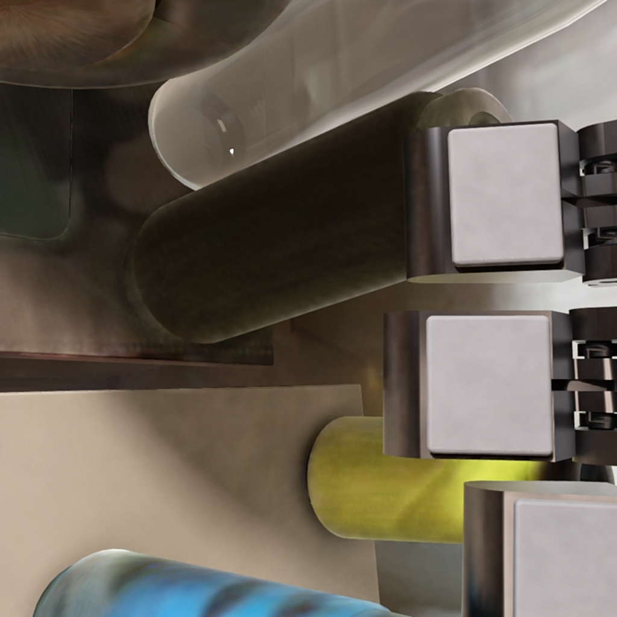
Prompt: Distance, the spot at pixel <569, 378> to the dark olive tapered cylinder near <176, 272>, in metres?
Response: 0.181 metres

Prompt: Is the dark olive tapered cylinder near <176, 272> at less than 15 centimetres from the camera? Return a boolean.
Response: False

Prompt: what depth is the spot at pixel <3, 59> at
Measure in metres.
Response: 0.153 metres

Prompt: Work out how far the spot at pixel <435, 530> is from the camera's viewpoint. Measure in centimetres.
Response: 26.2 centimetres

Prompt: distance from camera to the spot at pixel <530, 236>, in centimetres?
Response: 12.5 centimetres

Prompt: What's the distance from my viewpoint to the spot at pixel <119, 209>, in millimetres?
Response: 328 millimetres

